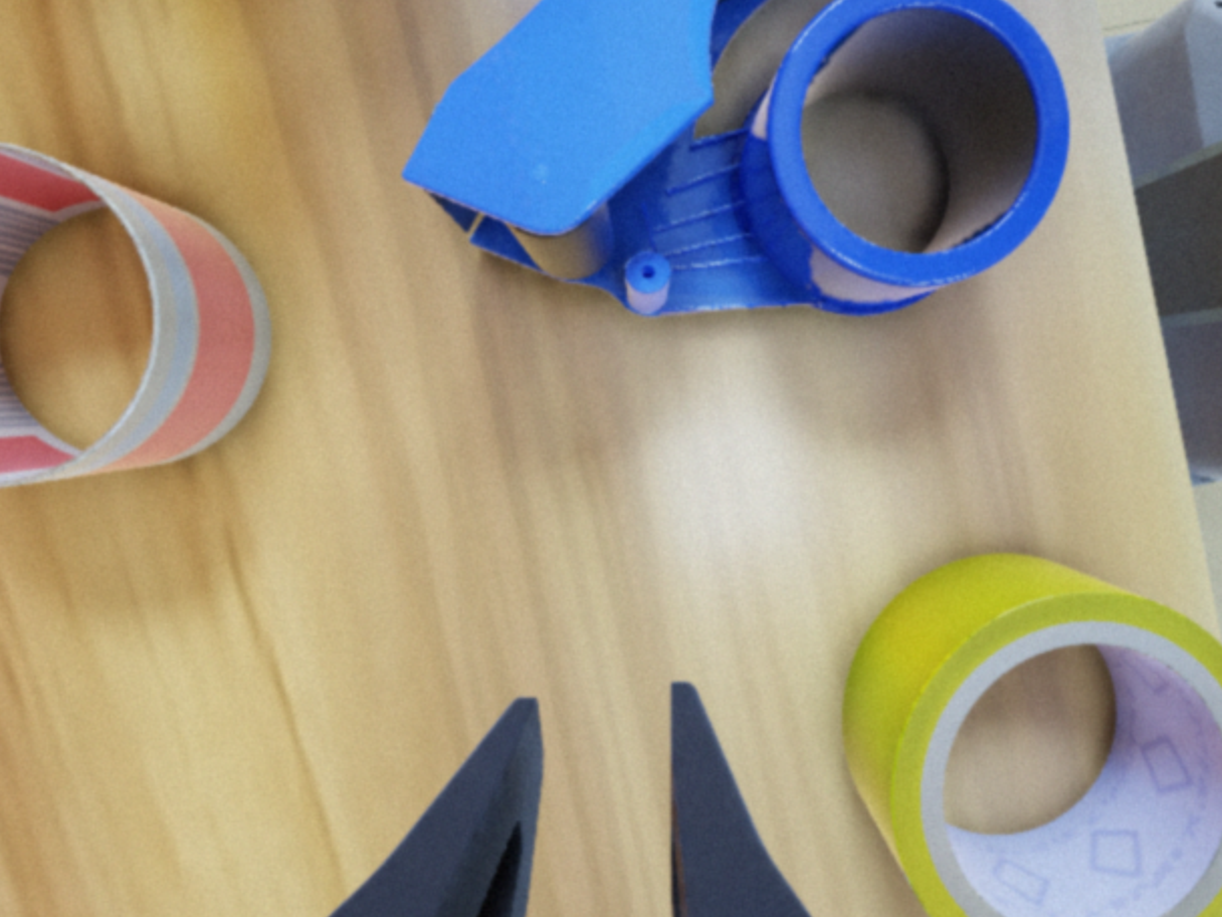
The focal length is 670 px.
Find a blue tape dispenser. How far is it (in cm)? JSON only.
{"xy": [672, 236], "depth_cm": 19.8}
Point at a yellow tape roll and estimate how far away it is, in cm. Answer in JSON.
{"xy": [1070, 889], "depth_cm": 18.8}
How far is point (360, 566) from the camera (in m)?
0.202
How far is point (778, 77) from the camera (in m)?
0.156
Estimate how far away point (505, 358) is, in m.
0.203
